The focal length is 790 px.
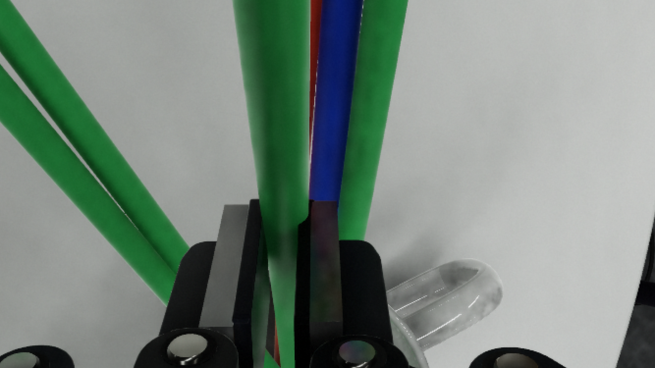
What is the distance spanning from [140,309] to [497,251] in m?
0.159

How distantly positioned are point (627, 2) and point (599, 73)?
3.3cm

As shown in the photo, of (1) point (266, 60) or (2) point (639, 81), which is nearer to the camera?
(1) point (266, 60)

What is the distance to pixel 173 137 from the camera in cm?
34.4

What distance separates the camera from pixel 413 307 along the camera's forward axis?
0.322 m

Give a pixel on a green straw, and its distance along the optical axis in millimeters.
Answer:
(371, 98), 167 millimeters

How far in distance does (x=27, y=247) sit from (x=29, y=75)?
19.4 centimetres

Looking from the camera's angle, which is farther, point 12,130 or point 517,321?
point 517,321

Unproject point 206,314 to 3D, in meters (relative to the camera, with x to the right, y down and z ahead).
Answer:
(-0.016, 0.018, 0.106)

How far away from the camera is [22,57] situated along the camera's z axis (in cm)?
16.4

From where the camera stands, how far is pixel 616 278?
348 mm

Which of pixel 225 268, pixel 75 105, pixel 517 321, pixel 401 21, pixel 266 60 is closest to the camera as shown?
pixel 266 60

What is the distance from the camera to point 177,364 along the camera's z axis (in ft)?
0.308

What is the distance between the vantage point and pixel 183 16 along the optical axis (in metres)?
0.344

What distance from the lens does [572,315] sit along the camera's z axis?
1.140 feet

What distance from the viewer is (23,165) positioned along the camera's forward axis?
342 mm

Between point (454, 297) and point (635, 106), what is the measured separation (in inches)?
5.76

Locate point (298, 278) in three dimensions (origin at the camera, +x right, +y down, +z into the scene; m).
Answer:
(-0.004, 0.014, 0.114)
